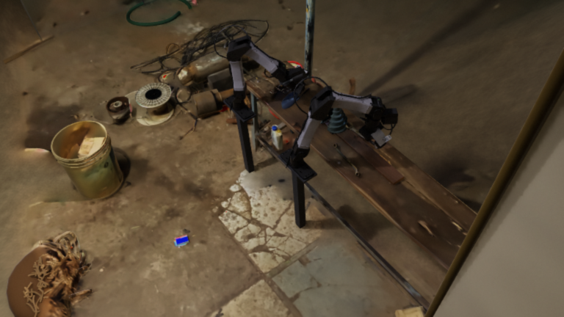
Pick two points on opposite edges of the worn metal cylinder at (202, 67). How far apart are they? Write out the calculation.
Actual span ≈ 16.0 cm
Opposite edges: (198, 58), (207, 79)
Apparent span = sqrt((207 - 198)^2 + (79 - 58)^2) = 23 px
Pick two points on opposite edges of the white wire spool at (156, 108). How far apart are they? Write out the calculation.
Actual span ≈ 30.0 cm
Opposite edges: (150, 83), (161, 126)
Apparent span = sqrt((161 - 150)^2 + (126 - 83)^2) = 44 px
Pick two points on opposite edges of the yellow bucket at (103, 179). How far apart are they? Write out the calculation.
Actual span ≈ 47.3 cm
Opposite edges: (70, 124), (106, 195)
Apparent span = sqrt((106 - 70)^2 + (195 - 124)^2) = 80 px
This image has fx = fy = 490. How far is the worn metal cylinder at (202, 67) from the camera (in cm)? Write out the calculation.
Depth = focal length * actual span / apparent span = 490 * 16.0 / 23 = 340.9 cm
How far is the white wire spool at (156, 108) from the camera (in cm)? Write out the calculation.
Depth = focal length * actual span / apparent span = 490 * 30.0 / 44 = 334.1 cm
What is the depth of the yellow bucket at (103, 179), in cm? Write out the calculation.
Depth = focal length * actual span / apparent span = 490 * 47.3 / 80 = 289.7 cm
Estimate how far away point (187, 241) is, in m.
2.72
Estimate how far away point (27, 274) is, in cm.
255.9
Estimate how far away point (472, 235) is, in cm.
130.5
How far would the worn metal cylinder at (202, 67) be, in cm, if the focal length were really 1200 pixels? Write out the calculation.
Depth = focal length * actual span / apparent span = 1200 * 16.0 / 23 = 834.8 cm
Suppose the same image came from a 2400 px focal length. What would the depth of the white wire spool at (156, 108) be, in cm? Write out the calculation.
Depth = focal length * actual span / apparent span = 2400 * 30.0 / 44 = 1636.4 cm
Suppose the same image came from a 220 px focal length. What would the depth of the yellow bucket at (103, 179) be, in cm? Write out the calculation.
Depth = focal length * actual span / apparent span = 220 * 47.3 / 80 = 130.1 cm
